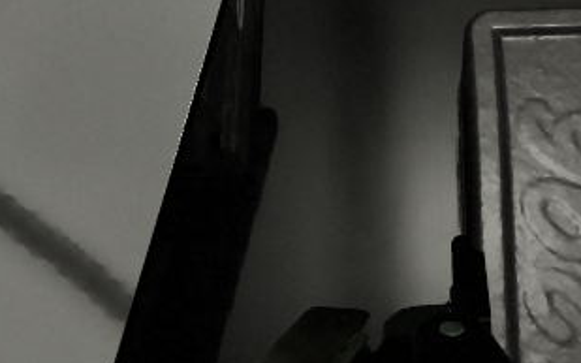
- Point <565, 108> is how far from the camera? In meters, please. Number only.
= 0.16
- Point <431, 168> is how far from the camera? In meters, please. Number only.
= 0.21
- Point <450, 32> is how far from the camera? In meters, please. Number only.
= 0.22
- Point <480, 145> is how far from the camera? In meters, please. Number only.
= 0.16
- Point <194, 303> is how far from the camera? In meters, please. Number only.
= 0.21
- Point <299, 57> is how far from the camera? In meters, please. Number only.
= 0.23
